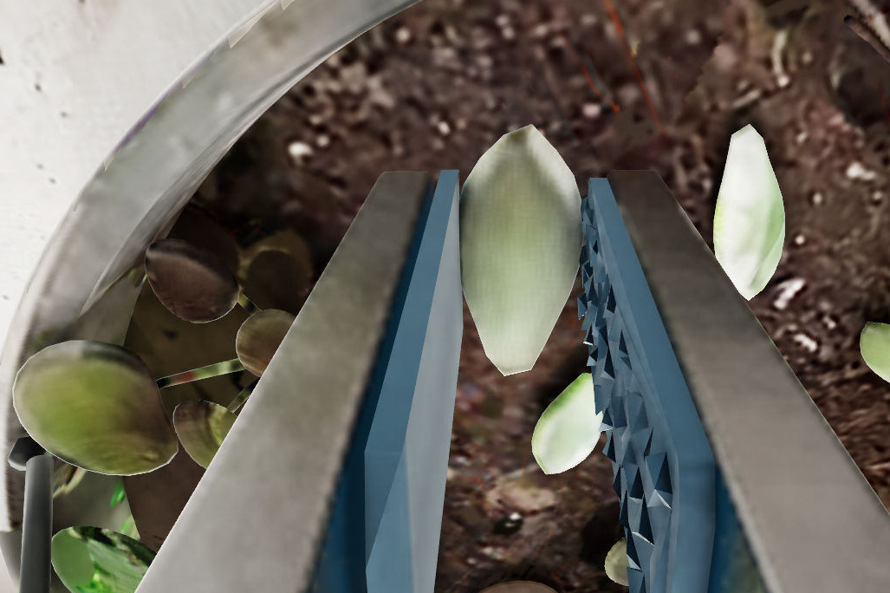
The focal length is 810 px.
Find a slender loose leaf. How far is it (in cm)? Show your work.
Location: (756, 252)
Edges: (714, 212), (784, 212)
Size in the image = 784 − 714 = 70 px
Actual size ≈ 1.1 cm
Depth = focal length × actual size ÷ size in the image = 810 × 1.1 ÷ 70 = 12.7 cm
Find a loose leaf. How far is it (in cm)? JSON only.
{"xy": [499, 225], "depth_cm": 9.0}
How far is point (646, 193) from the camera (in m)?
0.084
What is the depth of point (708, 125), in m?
0.132
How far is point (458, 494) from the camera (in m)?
0.171
